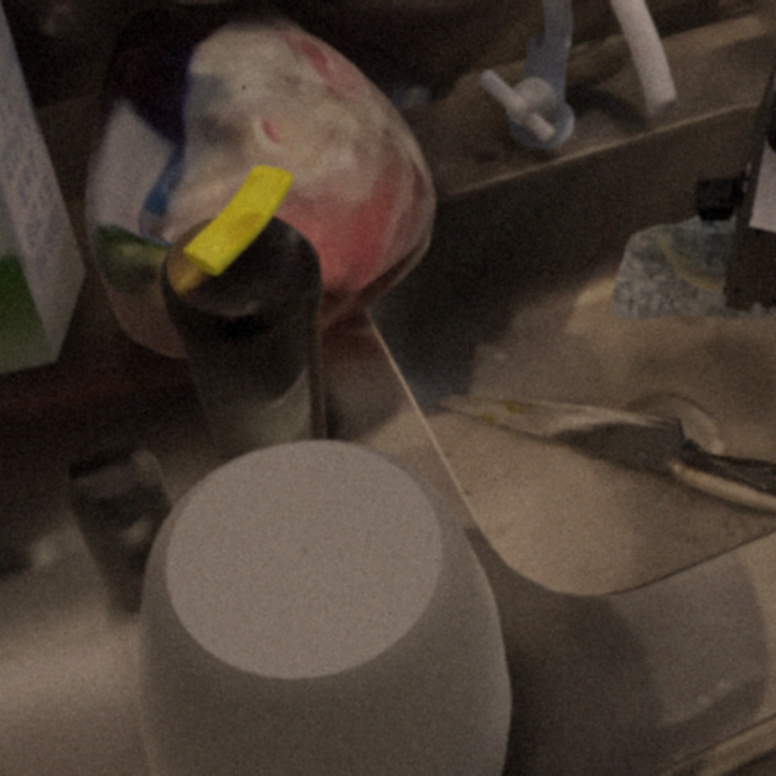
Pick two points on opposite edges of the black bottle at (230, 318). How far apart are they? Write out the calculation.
True size ≈ 8.1 cm
Endpoints: (178, 333), (323, 294)
Apparent size = sqrt((323 - 178)^2 + (333 - 294)^2) = 150 px
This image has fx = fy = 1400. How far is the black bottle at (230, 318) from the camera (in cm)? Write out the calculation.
Depth = focal length * true size / apparent size = 1400 * 8.1 / 150 = 75.6 cm
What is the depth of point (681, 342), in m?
1.195
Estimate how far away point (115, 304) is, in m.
0.887
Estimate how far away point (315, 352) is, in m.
0.815
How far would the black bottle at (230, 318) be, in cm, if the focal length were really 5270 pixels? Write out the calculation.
Depth = focal length * true size / apparent size = 5270 * 8.1 / 150 = 284.6 cm
